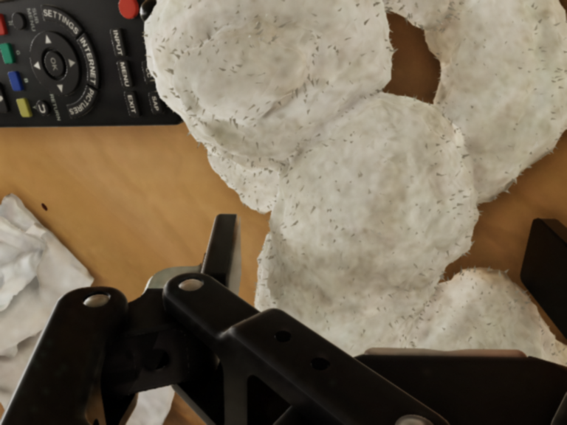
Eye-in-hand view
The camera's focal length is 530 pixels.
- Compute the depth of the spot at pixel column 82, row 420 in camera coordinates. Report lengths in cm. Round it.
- 8 centimeters
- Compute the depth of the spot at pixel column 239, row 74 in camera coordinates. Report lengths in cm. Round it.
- 11 centimeters
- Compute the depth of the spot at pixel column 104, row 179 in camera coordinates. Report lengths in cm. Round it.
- 25 centimeters
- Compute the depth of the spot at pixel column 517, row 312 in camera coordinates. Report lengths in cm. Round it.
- 15 centimeters
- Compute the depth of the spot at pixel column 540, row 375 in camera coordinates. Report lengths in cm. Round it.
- 9 centimeters
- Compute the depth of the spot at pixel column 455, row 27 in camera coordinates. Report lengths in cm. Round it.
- 14 centimeters
